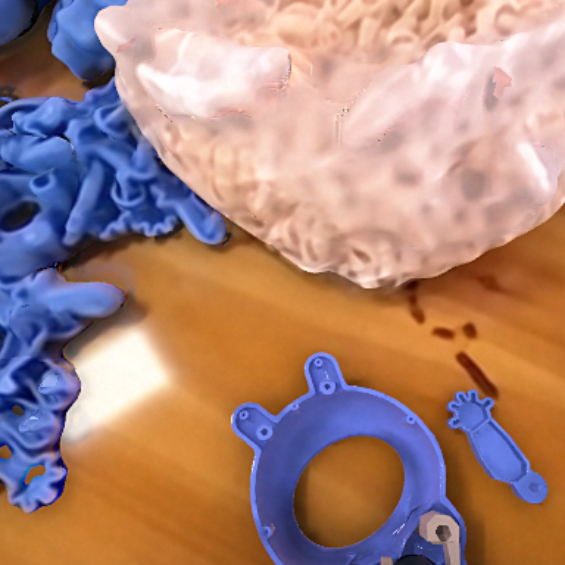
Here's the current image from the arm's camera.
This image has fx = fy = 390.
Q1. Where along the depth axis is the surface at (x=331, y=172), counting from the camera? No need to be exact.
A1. 14cm

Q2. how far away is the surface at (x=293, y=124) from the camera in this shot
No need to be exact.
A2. 15cm

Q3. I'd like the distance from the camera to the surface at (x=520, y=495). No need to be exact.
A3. 12cm

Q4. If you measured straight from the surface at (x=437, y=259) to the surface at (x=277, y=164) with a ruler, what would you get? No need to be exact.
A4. 7cm

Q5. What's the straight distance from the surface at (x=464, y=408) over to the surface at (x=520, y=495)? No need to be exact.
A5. 3cm

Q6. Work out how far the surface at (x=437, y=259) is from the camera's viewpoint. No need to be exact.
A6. 14cm

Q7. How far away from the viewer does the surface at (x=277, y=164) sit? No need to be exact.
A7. 14cm

